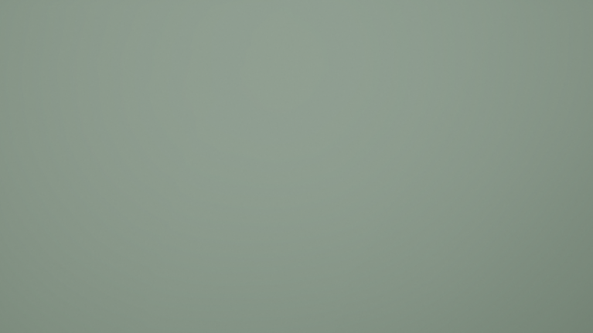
1. What distance separates pixel (451, 18) from the camera?
a. 36 cm
b. 23 cm
b. 23 cm
2. Does pixel (463, 144) lie beyond 52 cm of the camera?
a. Yes
b. No
b. No
3. What distance separates pixel (383, 18) from the camera?
a. 6 cm
b. 14 cm
c. 22 cm
d. 9 cm
c. 22 cm
4. quick check: pixel (235, 268) or pixel (470, 205) closer to cam?
a. pixel (235, 268)
b. pixel (470, 205)
a. pixel (235, 268)
5. When you look at this photo, can you tell me which of the two, pixel (56, 81) or pixel (435, 59), is positioned farther away from the camera that took it?
a. pixel (435, 59)
b. pixel (56, 81)
a. pixel (435, 59)
